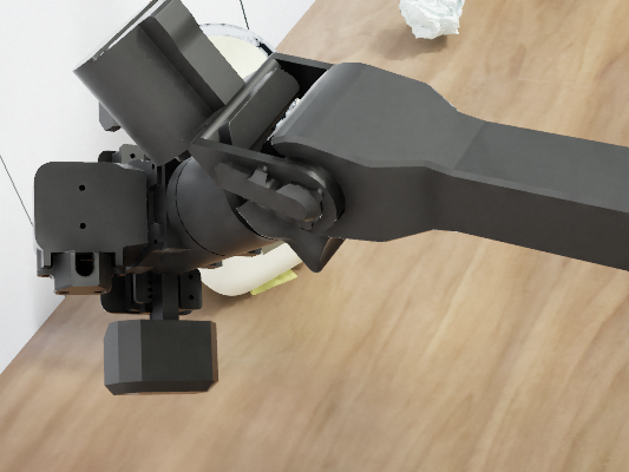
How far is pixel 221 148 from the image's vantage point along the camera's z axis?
0.511 m

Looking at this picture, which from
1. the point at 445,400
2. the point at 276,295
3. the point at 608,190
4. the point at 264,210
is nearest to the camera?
the point at 608,190

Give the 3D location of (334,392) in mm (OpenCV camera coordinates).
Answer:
(16, 122, 903)

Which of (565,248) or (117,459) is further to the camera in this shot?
(117,459)

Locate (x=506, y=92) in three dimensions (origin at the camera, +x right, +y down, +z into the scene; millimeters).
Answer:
(193, -144, 1160)

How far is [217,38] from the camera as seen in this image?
93.1 centimetres

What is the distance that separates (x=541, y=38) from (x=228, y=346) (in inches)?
19.84

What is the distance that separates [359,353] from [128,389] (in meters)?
0.337

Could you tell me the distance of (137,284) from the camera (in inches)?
25.19

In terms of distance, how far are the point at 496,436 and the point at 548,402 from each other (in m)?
0.048

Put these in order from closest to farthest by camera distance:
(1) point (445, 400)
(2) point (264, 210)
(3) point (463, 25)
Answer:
(2) point (264, 210) < (1) point (445, 400) < (3) point (463, 25)

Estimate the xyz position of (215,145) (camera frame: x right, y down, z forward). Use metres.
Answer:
(-0.044, -0.040, 0.513)

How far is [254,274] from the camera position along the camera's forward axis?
3.203 ft

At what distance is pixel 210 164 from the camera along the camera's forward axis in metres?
0.519

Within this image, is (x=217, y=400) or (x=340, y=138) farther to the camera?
(x=217, y=400)

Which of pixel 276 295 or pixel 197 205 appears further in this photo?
pixel 276 295

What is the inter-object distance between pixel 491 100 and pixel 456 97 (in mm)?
38

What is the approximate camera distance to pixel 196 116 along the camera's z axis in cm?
53.7

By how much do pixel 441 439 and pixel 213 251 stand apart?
327 millimetres

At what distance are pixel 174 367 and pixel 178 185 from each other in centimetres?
10.7

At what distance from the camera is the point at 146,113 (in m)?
0.536

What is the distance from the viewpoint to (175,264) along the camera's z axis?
0.622 meters

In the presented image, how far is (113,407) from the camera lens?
0.938 metres
